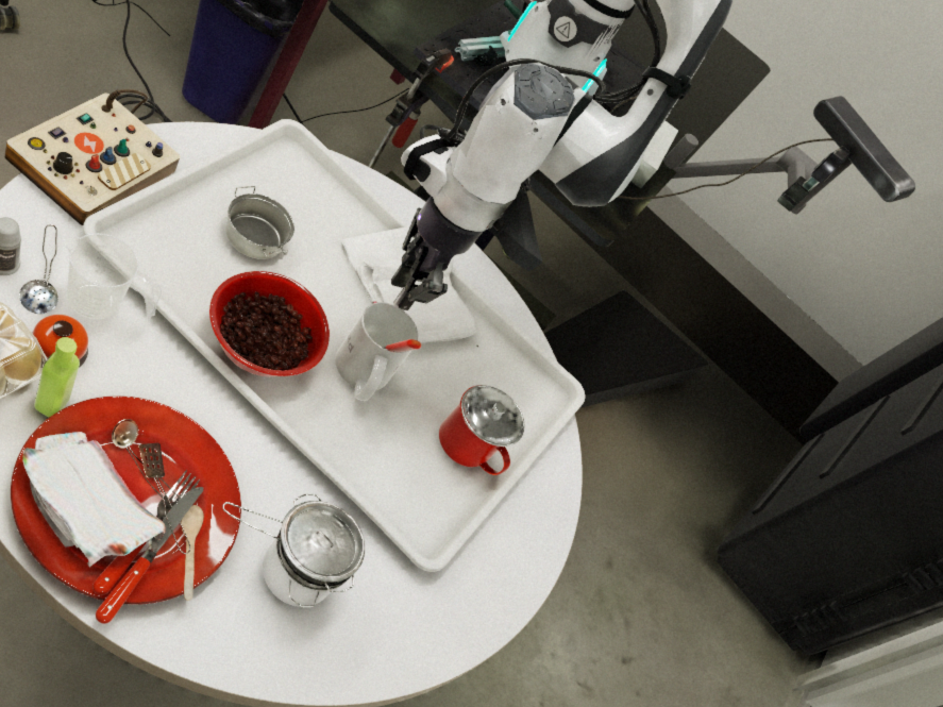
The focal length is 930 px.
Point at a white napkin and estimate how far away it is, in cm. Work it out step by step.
Location: (94, 517)
Opposite edges: (51, 527), (117, 473)
Apparent size = √((117 − 51)² + (527 − 473)²) = 85 px
Actual size ≈ 9.6 cm
Distance from the camera = focal length × actual size ÷ apparent size = 930 × 9.6 ÷ 85 = 105.0 cm
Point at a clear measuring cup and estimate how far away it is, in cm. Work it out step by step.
Location: (91, 267)
Opposite edges: (68, 273), (155, 280)
Apparent size = √((155 − 68)² + (280 − 273)²) = 87 px
Actual size ≈ 10.3 cm
Distance from the camera = focal length × actual size ÷ apparent size = 930 × 10.3 ÷ 87 = 110.1 cm
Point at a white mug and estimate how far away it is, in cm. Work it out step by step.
Location: (365, 365)
Opposite edges: (350, 331), (398, 368)
Apparent size = √((398 − 350)² + (368 − 331)²) = 61 px
Actual size ≈ 8.1 cm
Distance from the camera = focal length × actual size ÷ apparent size = 930 × 8.1 ÷ 61 = 123.5 cm
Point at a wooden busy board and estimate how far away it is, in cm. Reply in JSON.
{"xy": [88, 140], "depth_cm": 130.2}
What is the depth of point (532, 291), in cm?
270.6
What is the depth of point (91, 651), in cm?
169.8
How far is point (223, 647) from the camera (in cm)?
102.5
